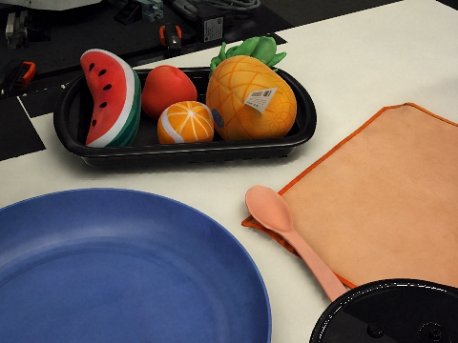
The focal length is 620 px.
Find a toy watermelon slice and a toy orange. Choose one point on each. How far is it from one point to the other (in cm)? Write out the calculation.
Toy watermelon slice: at (115, 128), depth ≈ 56.6 cm
Toy orange: at (186, 120), depth ≈ 57.0 cm
Offset in the image plane ≈ 6.5 cm
Depth offset = 57.0 − 56.6 = 0.4 cm
Straight-line distance = √(offset in the image plane² + depth offset²) = √(6.5² + 0.4²) = 6.5 cm
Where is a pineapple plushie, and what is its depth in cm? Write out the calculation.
Pixel: (245, 86)
Opposite edges: (207, 90), (288, 86)
Apparent size = √((288 − 207)² + (90 − 86)²) = 81 px
Physical size ≈ 7.9 cm
Depth = focal length × physical size ÷ apparent size = 620 × 7.9 ÷ 81 = 60.5 cm
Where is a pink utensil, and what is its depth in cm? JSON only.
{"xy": [269, 212], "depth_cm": 53.0}
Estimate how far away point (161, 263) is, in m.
0.48
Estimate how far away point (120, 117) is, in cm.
57.1
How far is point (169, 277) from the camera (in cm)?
47.2
